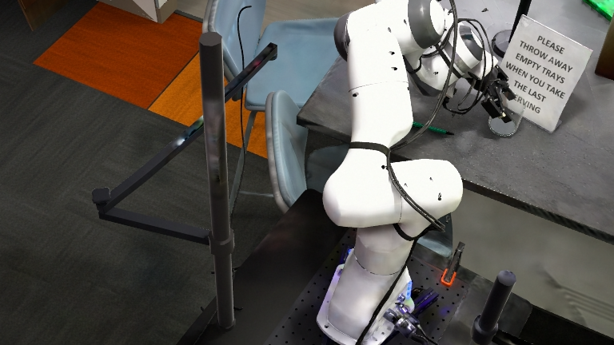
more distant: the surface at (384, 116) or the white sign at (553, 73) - The white sign at (553, 73).
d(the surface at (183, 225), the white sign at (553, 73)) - 110 cm.
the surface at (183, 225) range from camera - 147 cm.
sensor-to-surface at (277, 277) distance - 178 cm.
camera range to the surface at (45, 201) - 314 cm.
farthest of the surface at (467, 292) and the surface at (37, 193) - The surface at (37, 193).
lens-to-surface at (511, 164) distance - 205 cm.
